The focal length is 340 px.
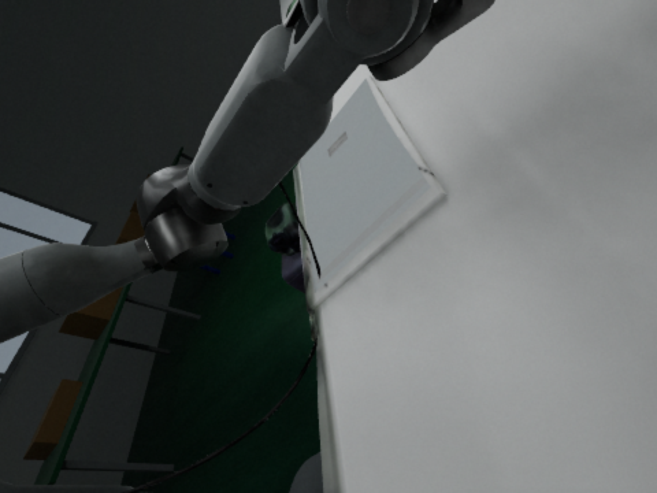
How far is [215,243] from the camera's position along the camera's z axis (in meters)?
0.440

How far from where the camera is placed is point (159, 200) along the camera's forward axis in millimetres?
401

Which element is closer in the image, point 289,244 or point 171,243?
point 171,243

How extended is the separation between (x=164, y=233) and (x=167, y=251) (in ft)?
0.072

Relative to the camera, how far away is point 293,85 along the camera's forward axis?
0.244 m

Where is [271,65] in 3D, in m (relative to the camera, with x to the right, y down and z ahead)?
(-0.041, -0.132, 0.245)

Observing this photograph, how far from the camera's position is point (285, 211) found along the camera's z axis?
3.733 feet

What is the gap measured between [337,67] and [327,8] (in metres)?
0.037

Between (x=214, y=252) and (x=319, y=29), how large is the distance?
314 millimetres

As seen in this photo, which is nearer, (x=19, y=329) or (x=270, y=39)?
(x=270, y=39)

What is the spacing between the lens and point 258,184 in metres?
0.323

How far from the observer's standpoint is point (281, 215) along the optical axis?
3.751 ft

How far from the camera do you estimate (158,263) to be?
0.443m

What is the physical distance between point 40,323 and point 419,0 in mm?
494

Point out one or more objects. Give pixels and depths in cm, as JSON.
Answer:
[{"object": "flat gray rectangle", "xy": [340, 196], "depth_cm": 58.0}]

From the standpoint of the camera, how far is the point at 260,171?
0.310 meters

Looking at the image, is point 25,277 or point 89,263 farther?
point 89,263

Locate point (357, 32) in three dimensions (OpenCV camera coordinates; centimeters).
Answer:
(1.9, -13.5, 21.1)
